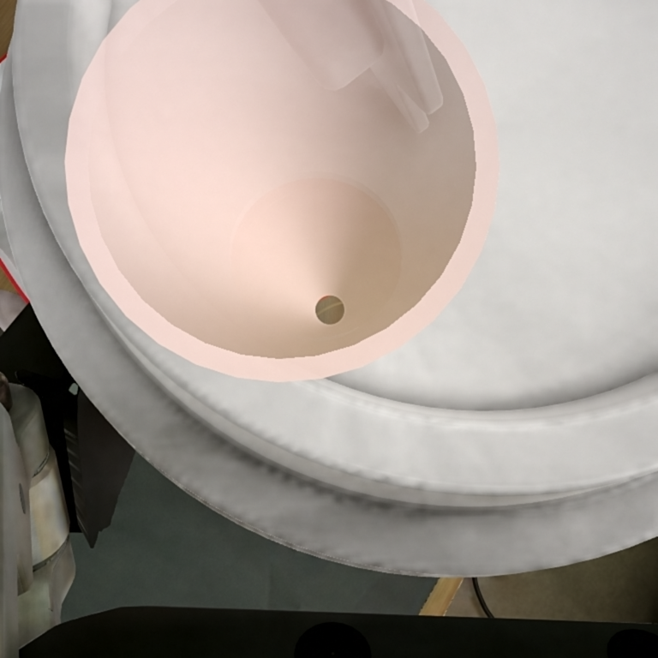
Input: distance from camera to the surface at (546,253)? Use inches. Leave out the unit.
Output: 2.3
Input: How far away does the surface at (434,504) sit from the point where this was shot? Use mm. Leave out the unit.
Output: 60
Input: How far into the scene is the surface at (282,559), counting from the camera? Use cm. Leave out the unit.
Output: 53.5
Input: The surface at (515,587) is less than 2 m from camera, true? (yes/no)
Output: Yes
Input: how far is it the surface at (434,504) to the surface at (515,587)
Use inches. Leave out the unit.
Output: 50.3
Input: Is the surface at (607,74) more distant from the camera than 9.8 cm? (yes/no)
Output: No
